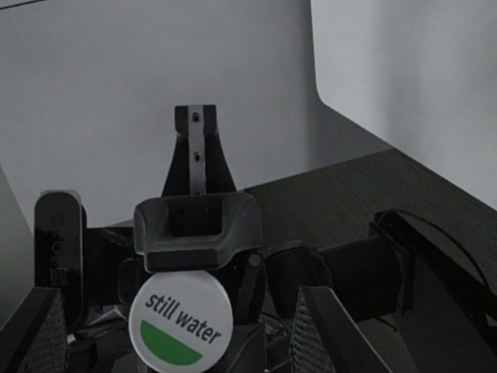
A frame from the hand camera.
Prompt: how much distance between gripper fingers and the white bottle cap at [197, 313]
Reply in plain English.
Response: Straight-line range from the fingertips to the white bottle cap at [197, 313]: 0.031 metres.

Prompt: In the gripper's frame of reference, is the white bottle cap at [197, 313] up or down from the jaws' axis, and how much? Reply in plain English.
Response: The up/down offset of the white bottle cap at [197, 313] from the tool axis, in the tool frame, is 0.021 metres down.

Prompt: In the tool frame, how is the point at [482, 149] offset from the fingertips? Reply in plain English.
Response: The fingertips will meet the point at [482, 149] after a gripper-frame move of 0.265 metres right, 0.112 metres down and 0.305 metres forward.

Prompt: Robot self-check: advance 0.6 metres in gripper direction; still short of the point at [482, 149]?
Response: no

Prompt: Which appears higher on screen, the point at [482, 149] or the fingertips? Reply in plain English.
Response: The point at [482, 149] is higher in the photo.

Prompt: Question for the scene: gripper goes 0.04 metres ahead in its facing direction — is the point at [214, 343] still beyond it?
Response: no

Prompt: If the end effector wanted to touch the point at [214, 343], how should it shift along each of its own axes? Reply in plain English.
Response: In the end effector's own frame, reaching the point at [214, 343] takes a move of 0.009 metres right, 0.028 metres down and 0.017 metres forward.

